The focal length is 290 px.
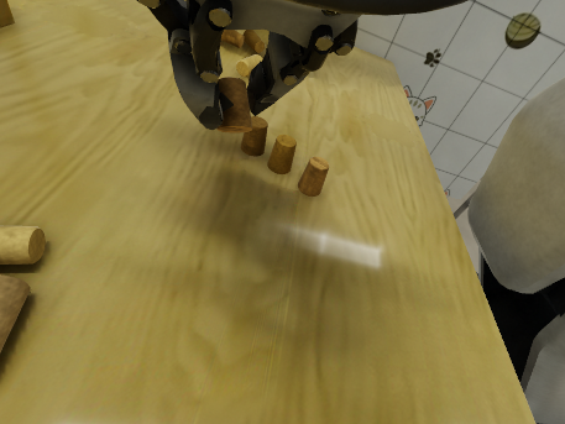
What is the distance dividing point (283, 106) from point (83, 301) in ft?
0.910

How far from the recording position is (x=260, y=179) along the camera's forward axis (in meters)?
0.257

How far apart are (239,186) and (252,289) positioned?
93 millimetres

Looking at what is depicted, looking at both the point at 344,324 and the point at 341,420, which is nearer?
the point at 341,420

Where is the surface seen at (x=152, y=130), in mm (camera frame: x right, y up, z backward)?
(-107, 71, -268)

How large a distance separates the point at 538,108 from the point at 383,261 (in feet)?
0.702

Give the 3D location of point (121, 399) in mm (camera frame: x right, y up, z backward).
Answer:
(-69, -83, -141)

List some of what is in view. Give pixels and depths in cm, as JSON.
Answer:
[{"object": "brown cork", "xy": [282, 157], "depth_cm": 25.4}]

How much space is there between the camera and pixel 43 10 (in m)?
0.360

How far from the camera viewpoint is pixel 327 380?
160 millimetres

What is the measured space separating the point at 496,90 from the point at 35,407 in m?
0.868

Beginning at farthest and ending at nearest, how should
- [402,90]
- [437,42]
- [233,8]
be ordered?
[437,42], [402,90], [233,8]

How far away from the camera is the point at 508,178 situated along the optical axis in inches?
10.40

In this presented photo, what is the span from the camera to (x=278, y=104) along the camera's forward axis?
35.5cm

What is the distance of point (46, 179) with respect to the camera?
21.1 centimetres

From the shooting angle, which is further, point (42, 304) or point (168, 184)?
point (168, 184)

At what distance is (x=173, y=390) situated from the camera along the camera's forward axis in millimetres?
146

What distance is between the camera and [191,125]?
285 mm
